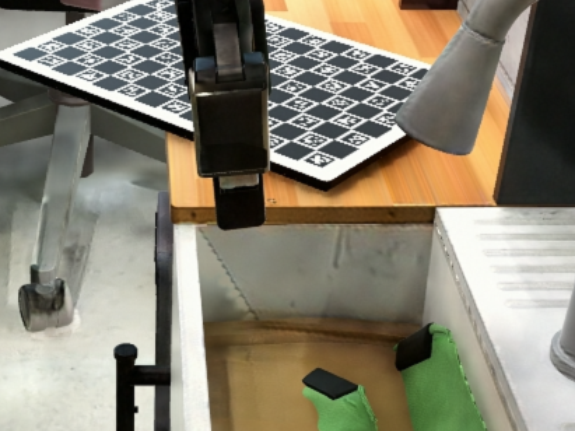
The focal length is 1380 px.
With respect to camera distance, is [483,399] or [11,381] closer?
[483,399]

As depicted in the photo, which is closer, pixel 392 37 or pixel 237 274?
pixel 237 274

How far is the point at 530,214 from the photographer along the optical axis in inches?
33.48

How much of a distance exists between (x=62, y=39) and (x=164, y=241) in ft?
0.562

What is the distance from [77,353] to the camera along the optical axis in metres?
1.692

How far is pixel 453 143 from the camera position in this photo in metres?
0.625

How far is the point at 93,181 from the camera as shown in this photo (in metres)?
2.095

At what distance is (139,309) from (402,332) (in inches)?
37.20

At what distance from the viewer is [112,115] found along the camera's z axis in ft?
6.387

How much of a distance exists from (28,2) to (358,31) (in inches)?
32.66

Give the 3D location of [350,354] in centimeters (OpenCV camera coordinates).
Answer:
(3.9, 8.7, 86.4)

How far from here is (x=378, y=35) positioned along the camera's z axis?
1.096 meters

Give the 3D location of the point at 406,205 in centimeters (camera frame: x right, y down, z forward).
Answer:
(7.3, -0.6, 85.0)

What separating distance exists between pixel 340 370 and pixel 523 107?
0.194 metres

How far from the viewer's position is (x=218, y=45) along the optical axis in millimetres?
535

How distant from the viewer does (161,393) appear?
105.0cm

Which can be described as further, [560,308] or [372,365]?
[372,365]
